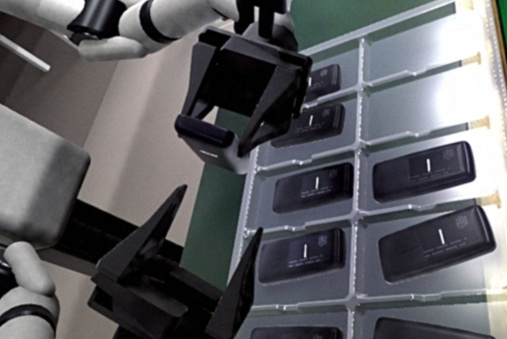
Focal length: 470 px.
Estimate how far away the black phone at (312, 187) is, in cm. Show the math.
Physical size ≈ 4.7 cm
Edge pixels: (309, 170), (317, 207)
Size in the image = √((317 - 309)² + (207 - 170)²) = 38 px
Depth = focal length × physical size / size in the image = 470 × 4.7 / 38 = 58.1 cm
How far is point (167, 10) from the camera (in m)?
0.594
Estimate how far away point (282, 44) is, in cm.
43.7
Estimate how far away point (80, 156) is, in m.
0.781
